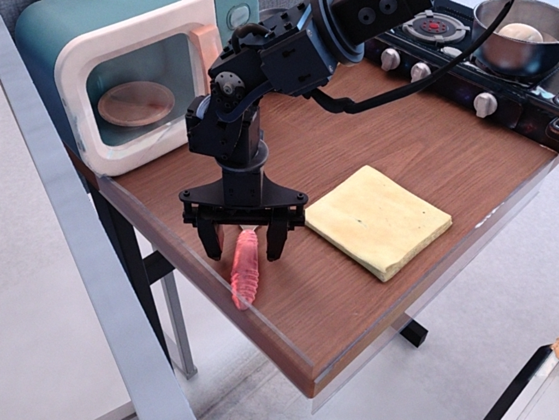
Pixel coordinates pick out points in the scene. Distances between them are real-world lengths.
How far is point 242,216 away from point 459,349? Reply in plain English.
The distance of point 242,216 from point 459,349 is about 0.959 m.
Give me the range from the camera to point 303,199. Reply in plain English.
In this image, the depth of point 303,199 is roughly 0.405 m.
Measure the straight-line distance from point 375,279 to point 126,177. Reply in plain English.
Straight-line distance, point 375,279 to point 126,177: 0.276 m.
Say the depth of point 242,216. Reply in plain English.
Measured from the camera, point 242,216 is 0.416 m away.
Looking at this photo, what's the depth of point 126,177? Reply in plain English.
The z-distance from the camera to point 126,177 is 0.537 m.
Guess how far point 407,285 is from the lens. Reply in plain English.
The distance between the lens and point 407,285 is 0.444 m.
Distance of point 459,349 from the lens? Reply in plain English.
The camera is separated from point 459,349 by 1.200 m.
